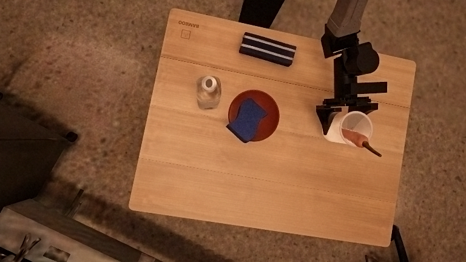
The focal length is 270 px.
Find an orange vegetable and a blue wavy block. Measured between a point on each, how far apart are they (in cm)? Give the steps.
Orange vegetable: pixel (352, 137), depth ~ 66.1 cm
Blue wavy block: pixel (246, 114), depth ~ 72.6 cm
Difference in the image plane ~ 26.9 cm
Depth difference = 72.6 - 66.1 = 6.5 cm
Total distance = sqrt(difference in the image plane**2 + depth difference**2) = sqrt(26.9**2 + 6.5**2) = 27.7 cm
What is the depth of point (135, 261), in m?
0.809
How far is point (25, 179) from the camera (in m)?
0.939
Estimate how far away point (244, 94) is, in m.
0.735
